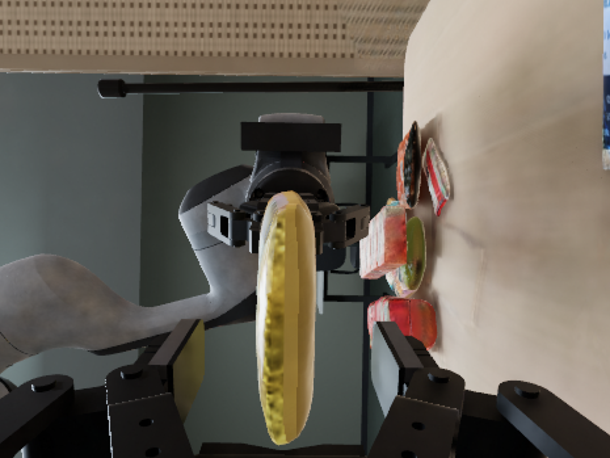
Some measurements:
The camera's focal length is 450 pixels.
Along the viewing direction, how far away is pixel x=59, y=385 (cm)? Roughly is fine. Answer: About 10 centimetres.
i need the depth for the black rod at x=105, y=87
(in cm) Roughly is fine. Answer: Maybe 90 centimetres.
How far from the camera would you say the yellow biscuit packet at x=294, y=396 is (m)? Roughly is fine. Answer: Roughly 0.16 metres.
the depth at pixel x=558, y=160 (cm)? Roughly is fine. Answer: Somewhere near 35 centimetres.
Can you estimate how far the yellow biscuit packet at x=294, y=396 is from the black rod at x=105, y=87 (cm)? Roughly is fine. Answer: Approximately 91 centimetres.
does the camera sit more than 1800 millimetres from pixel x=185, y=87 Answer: No.
